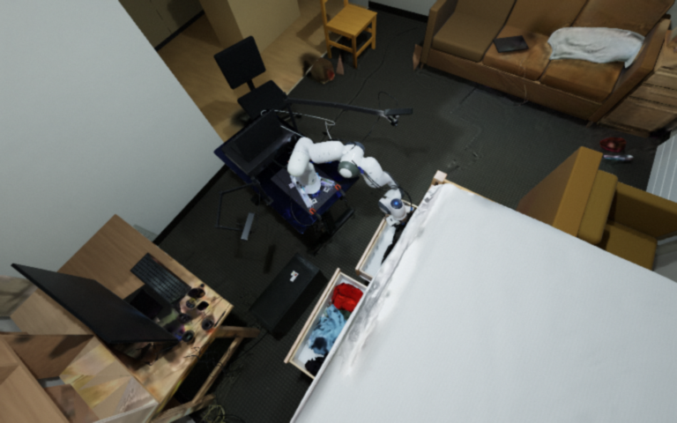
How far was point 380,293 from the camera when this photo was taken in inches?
48.26

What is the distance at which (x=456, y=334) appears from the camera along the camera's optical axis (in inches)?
43.95

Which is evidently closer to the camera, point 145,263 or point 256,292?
point 145,263

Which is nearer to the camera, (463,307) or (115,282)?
(463,307)

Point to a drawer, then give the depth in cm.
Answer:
[297,358], 166.3 cm

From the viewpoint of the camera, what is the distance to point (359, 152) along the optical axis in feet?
4.668

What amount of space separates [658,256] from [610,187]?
95.8cm

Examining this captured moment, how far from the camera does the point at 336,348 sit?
120.7 cm

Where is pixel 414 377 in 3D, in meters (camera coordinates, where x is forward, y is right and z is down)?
(1.068, 0.304, 0.662)

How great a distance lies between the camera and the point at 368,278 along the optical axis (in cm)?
179.4

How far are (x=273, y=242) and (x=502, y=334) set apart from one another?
201.4 centimetres

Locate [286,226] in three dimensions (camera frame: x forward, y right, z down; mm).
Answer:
(2681, -516, 145)

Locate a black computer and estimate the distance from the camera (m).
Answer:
(278,294), 1.948 m

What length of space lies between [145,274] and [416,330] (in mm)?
1707

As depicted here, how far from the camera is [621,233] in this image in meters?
1.903

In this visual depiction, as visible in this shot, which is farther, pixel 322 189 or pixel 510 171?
pixel 510 171

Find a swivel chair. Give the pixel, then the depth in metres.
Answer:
[267, 100], 2.783 metres

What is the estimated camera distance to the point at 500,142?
284.4 centimetres

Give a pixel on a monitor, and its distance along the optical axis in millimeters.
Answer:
(121, 324), 1258 millimeters

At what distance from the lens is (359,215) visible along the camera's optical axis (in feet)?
8.698

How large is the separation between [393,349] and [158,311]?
4.747 ft
